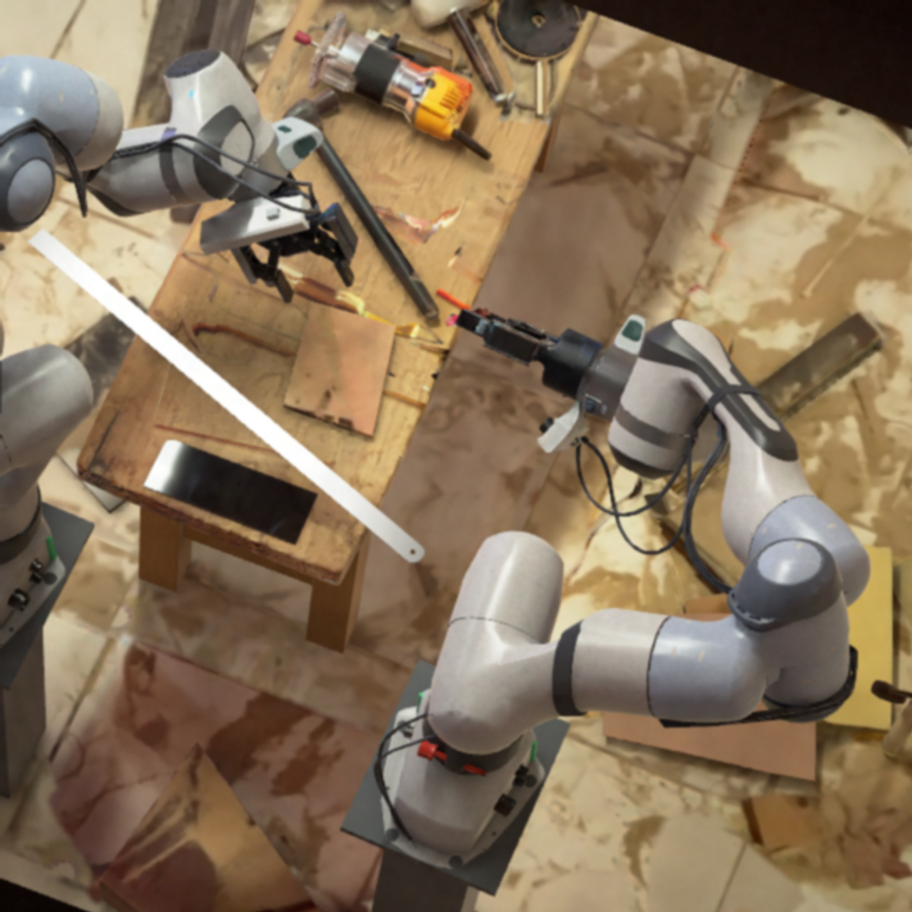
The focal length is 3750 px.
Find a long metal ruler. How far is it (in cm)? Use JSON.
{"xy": [382, 532], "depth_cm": 446.1}
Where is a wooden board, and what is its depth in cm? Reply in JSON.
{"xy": [333, 389], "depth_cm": 451.9}
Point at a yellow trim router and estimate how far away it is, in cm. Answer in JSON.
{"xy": [394, 85], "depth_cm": 464.4}
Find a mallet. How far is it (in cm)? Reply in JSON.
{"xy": [482, 65], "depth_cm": 470.9}
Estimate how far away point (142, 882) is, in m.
4.797
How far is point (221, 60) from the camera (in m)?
4.249
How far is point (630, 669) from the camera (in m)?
3.954
